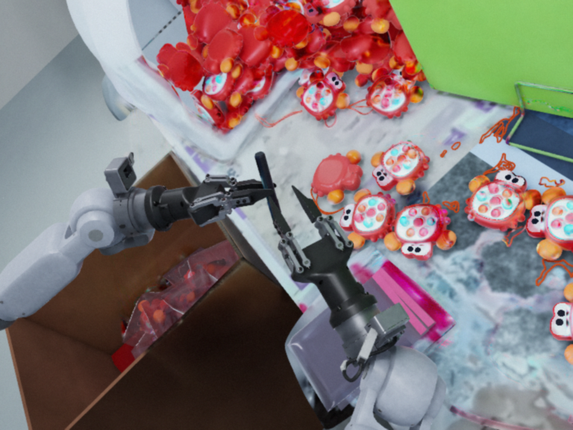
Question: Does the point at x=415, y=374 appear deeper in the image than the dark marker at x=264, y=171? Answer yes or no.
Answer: No.

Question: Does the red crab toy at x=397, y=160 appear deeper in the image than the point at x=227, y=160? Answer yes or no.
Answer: No.

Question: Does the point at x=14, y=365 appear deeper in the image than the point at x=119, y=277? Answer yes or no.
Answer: No.

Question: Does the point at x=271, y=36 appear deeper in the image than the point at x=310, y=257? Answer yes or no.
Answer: Yes.

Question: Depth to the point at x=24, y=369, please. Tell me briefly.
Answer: Roughly 1233 mm.

